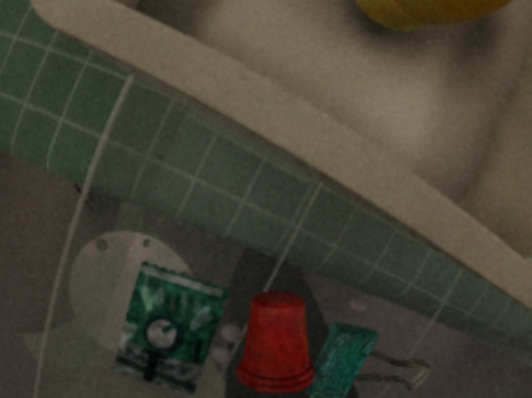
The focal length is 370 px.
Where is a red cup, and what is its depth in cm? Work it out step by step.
Position in the image: (294, 371)
Opposite edges: (275, 291), (275, 391)
Size in pixels = 391 - 291 = 100 px
Real size: about 3.6 cm
Depth = focal length * real size / size in pixels = 370 * 3.6 / 100 = 13.3 cm
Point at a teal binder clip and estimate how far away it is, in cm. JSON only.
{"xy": [328, 367], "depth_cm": 14.3}
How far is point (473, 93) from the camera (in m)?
0.068
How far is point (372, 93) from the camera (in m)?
0.067
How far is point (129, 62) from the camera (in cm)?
3.8
